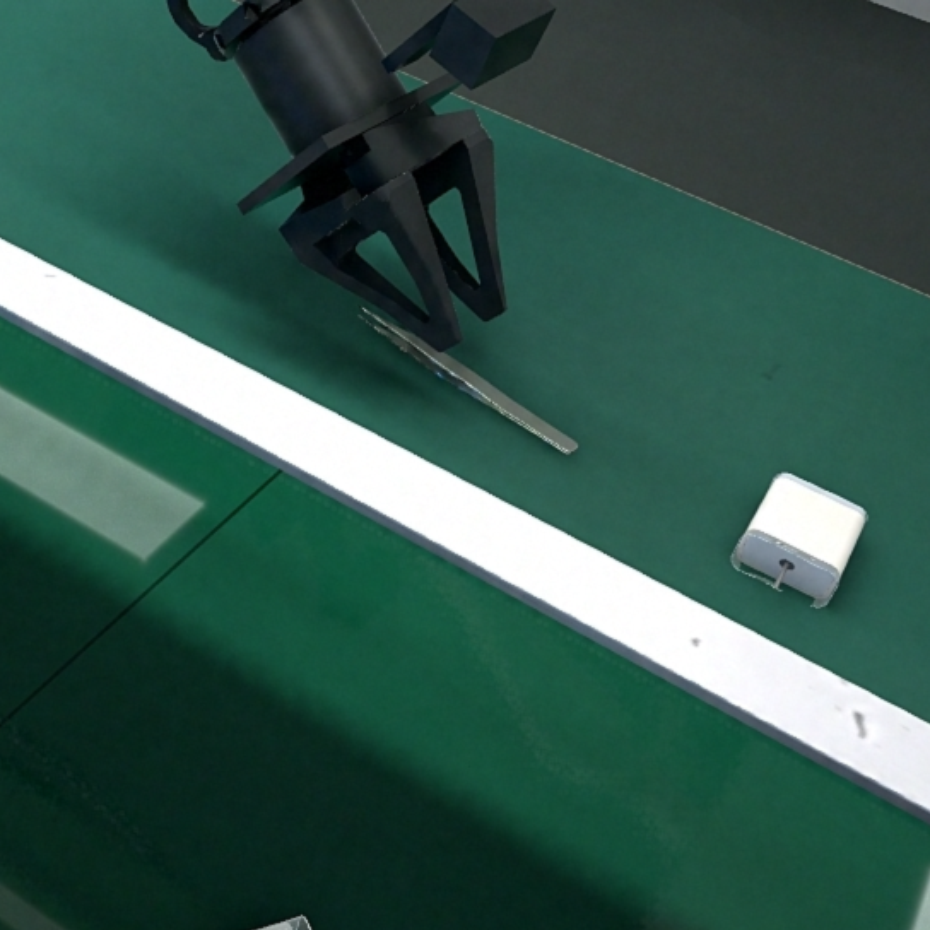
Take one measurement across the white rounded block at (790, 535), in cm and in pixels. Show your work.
Physical span ≈ 4.0 cm
Edges: (754, 517), (847, 564)
Span in pixels = sqrt((847 - 754)^2 + (564 - 517)^2) = 104 px
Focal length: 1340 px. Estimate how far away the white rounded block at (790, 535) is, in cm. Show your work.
Depth = focal length * physical span / span in pixels = 1340 * 4.0 / 104 = 51.5 cm
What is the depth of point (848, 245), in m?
2.206
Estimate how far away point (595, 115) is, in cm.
241.0
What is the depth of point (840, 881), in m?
0.453
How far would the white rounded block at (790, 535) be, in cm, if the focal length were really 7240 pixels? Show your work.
Depth = focal length * physical span / span in pixels = 7240 * 4.0 / 104 = 278.5 cm
